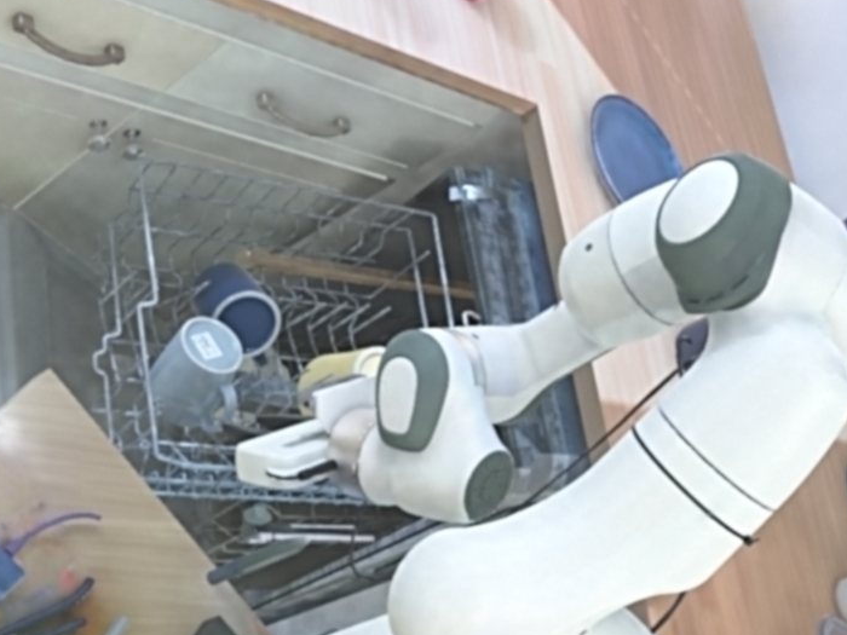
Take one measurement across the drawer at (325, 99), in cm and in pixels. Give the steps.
Physical span ≈ 7.9 cm
Edge pixels: (314, 137), (333, 77)
Span in the image = √((333 - 314)² + (137 - 77)²) = 63 px
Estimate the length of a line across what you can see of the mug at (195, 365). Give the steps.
Physical span ≈ 12.4 cm
Edge pixels: (189, 426), (200, 317)
Span in the image = √((200 - 189)² + (426 - 317)²) = 110 px
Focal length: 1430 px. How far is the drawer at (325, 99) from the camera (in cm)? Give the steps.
Depth = focal length · physical span / span in the image = 1430 · 7.9 / 63 = 179.3 cm
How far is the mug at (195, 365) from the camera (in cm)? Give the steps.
Depth = focal length · physical span / span in the image = 1430 · 12.4 / 110 = 161.2 cm
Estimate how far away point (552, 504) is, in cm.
101.9
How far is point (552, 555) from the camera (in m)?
0.98
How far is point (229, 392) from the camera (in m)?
1.56
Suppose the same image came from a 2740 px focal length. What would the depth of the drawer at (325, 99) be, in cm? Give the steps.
Depth = focal length · physical span / span in the image = 2740 · 7.9 / 63 = 343.6 cm
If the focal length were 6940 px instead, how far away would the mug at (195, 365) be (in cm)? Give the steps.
Depth = focal length · physical span / span in the image = 6940 · 12.4 / 110 = 782.3 cm
